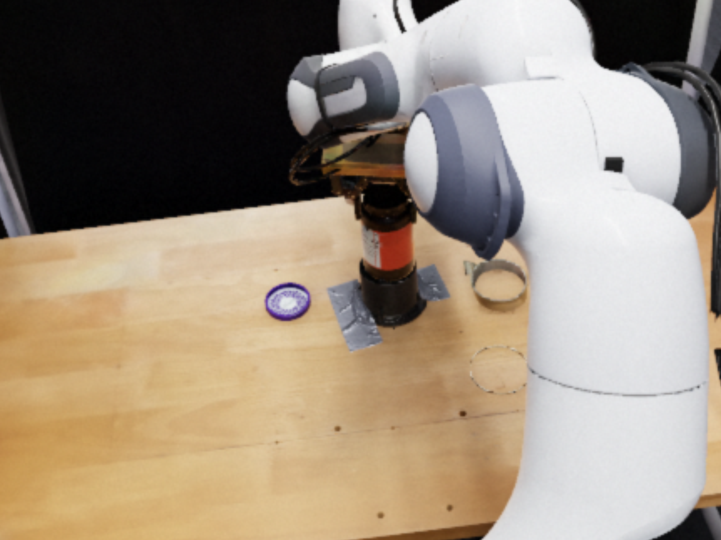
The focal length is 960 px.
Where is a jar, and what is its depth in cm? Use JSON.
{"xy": [380, 204], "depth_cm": 125.2}
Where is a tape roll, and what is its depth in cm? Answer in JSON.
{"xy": [516, 301], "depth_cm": 133.3}
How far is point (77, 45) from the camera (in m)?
1.622
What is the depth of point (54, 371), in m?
1.319
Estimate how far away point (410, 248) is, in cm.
129.0
